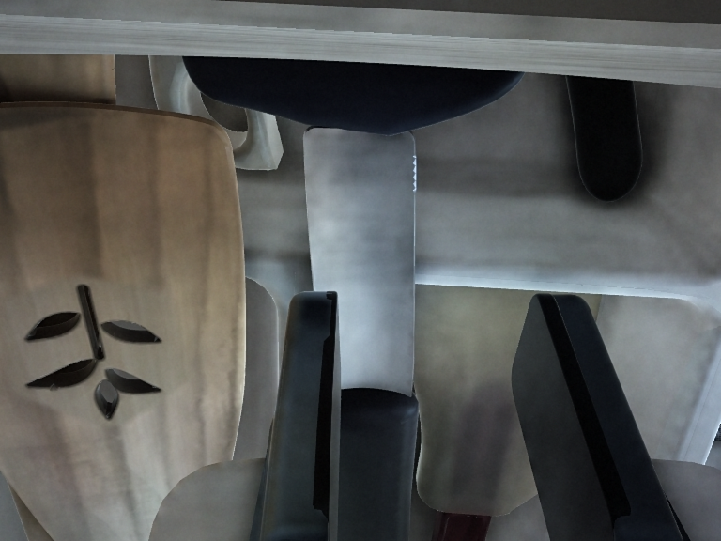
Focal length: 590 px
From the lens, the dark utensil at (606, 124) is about 0.138m away.
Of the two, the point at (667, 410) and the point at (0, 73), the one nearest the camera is the point at (0, 73).
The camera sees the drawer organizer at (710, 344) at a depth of 0.128m.
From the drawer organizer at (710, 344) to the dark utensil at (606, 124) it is 0.054m.
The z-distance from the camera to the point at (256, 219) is 0.131m.
